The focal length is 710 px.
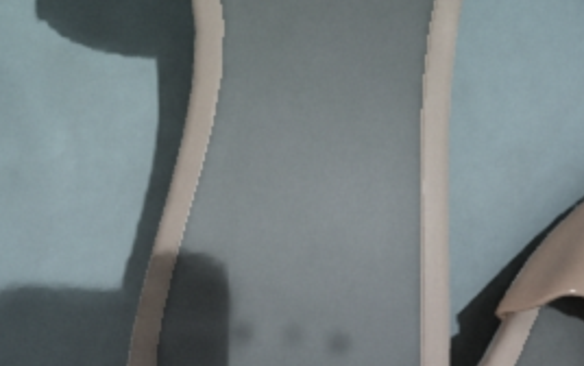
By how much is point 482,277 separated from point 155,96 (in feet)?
0.332

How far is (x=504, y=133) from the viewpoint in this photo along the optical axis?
200 mm

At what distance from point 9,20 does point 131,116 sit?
0.124 ft

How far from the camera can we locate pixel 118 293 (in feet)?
0.588

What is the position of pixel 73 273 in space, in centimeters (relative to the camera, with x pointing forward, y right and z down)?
(17.7, -5.5, 2.2)

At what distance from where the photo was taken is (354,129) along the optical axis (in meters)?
0.130

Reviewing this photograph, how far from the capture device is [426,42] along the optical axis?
0.441 feet

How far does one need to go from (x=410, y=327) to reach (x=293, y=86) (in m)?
0.048

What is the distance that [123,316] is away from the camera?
0.179 metres

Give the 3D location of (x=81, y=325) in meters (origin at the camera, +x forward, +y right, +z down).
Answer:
(0.177, -0.052, 0.035)

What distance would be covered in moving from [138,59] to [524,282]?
0.369ft

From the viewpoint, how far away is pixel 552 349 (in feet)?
0.595

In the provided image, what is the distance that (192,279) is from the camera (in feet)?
0.408

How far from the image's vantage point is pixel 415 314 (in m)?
0.124

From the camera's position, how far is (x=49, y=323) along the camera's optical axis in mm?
176

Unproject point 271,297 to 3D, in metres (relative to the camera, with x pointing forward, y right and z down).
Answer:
(0.125, -0.004, 0.020)
